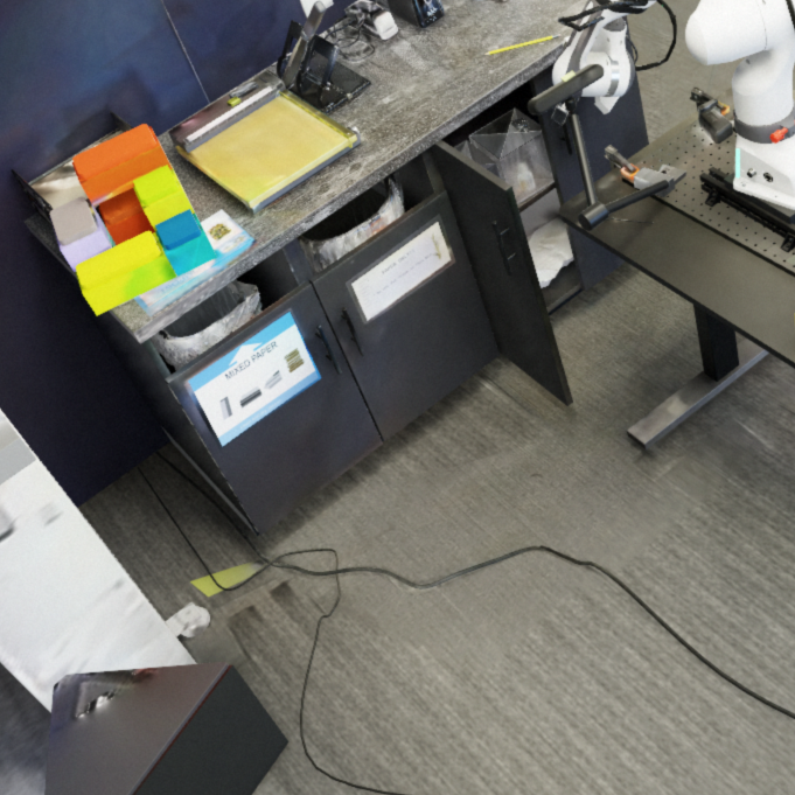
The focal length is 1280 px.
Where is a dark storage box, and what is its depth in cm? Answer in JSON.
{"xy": [154, 792], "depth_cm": 260.4}
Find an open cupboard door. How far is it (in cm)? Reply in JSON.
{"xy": [517, 277], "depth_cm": 303.7}
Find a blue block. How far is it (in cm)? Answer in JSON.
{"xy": [187, 235], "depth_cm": 275.6}
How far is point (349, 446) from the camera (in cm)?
329.8
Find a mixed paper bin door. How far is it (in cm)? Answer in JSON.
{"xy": [292, 440], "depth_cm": 316.6}
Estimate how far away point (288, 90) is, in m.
3.190
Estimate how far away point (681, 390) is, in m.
3.256
